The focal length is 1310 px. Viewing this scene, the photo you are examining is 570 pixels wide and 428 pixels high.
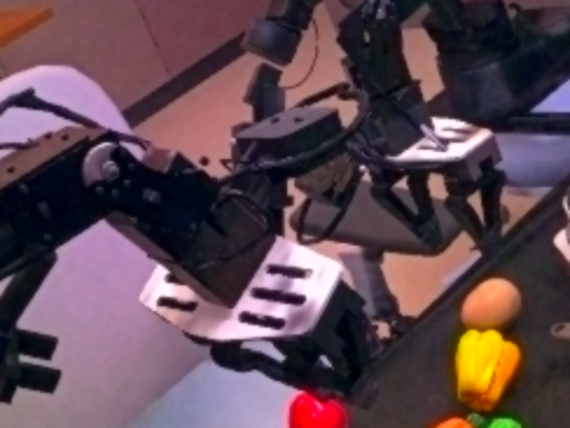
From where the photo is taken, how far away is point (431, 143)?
1.050m

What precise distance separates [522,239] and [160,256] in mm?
678

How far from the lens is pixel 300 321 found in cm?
64.8

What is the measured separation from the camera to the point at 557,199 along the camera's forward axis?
132.3 centimetres

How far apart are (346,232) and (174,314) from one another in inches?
33.62

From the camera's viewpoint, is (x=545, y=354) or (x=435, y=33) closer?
(x=545, y=354)

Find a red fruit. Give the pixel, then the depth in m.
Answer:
[321, 426], 1.069 m

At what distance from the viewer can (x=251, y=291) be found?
2.263ft

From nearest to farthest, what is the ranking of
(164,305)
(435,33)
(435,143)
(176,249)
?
(176,249)
(164,305)
(435,143)
(435,33)

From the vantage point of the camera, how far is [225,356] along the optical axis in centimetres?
73.7

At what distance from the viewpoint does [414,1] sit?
101.6cm

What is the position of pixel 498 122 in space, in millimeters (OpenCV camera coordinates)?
(248, -106, 1520)

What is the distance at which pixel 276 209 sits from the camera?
4.311 feet

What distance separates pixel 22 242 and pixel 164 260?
8.0 centimetres

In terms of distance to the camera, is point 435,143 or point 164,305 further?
point 435,143

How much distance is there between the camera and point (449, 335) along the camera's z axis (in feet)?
3.873

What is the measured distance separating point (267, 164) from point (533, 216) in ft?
2.231

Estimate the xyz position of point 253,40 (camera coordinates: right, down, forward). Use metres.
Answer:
(-0.032, -0.177, 1.334)
